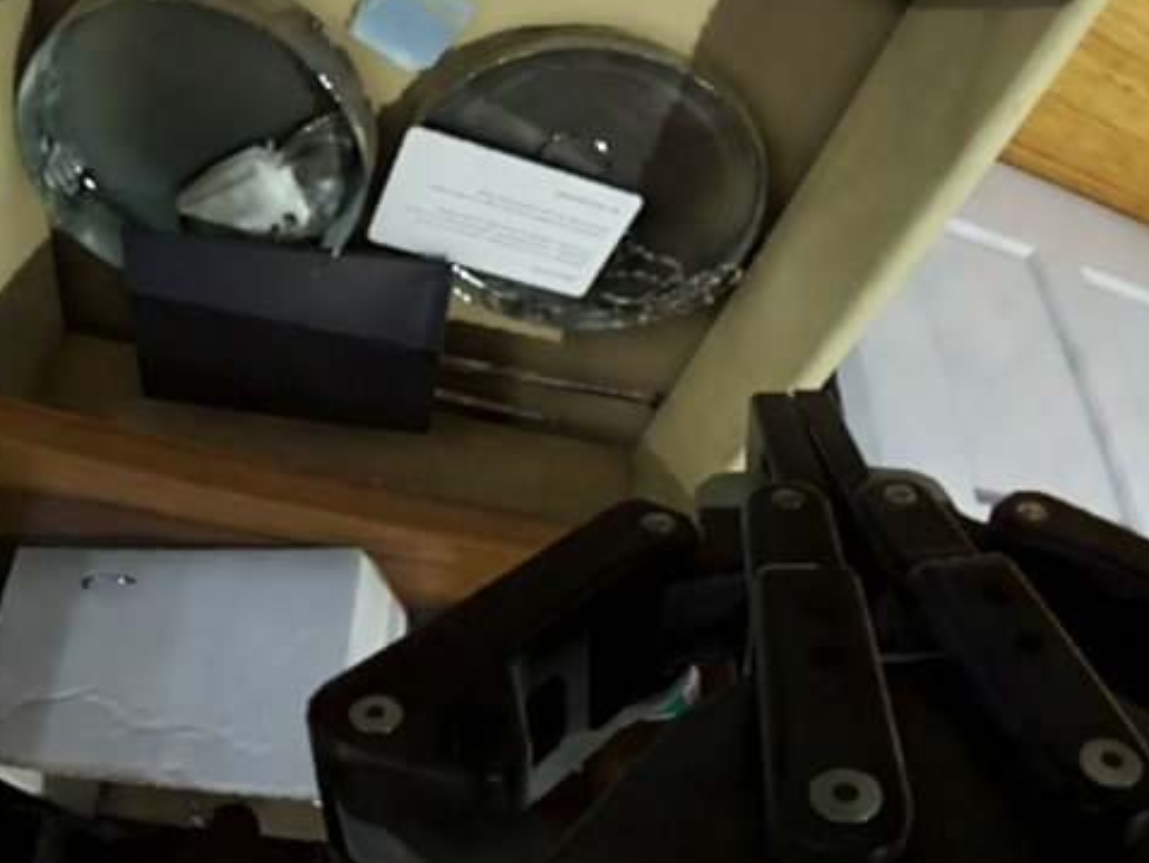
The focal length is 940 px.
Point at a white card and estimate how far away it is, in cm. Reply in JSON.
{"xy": [549, 217], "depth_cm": 33.1}
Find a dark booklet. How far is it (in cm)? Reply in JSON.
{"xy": [284, 347], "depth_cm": 35.3}
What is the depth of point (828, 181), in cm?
30.6
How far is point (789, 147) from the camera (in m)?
0.322
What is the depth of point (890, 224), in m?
0.261
